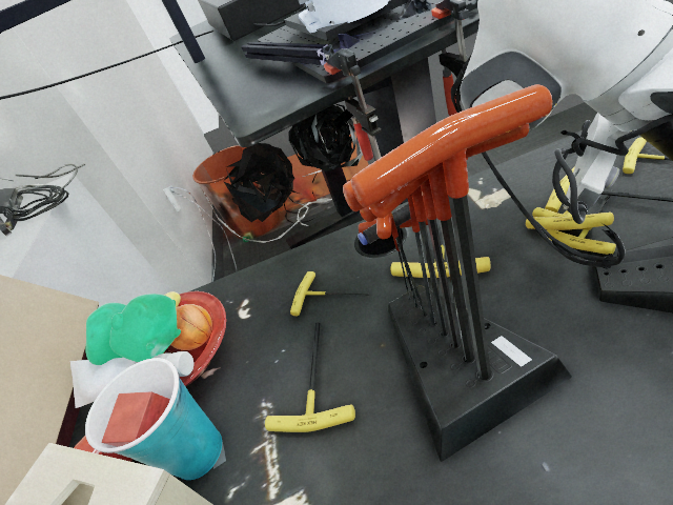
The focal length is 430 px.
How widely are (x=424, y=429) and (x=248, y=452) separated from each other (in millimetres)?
196

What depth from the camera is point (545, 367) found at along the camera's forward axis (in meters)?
0.398

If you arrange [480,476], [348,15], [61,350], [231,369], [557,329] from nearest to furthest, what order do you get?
[480,476] < [557,329] < [231,369] < [61,350] < [348,15]

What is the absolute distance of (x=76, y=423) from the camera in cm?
59.0

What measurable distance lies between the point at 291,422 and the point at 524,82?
0.410m

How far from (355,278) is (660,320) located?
0.356m

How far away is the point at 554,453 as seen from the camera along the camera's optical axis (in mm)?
382

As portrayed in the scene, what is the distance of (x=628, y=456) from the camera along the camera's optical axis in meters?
0.363

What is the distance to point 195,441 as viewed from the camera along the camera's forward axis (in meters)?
0.442

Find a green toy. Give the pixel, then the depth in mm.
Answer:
[131,323], 495 mm

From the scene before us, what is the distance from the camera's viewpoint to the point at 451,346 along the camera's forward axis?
0.454 metres

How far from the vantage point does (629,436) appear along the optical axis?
0.374 metres

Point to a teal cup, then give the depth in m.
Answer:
[180, 431], 0.420 m

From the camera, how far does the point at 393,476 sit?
41.1cm

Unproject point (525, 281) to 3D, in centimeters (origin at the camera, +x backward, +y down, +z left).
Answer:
(-52.6, 3.5, -23.1)

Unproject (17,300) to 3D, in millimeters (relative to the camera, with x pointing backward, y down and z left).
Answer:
(-625, 70, 465)

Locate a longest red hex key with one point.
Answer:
(403, 161)

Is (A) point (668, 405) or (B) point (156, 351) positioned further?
(B) point (156, 351)

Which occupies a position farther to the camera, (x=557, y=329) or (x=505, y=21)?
(x=557, y=329)

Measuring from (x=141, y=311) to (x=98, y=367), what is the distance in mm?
110
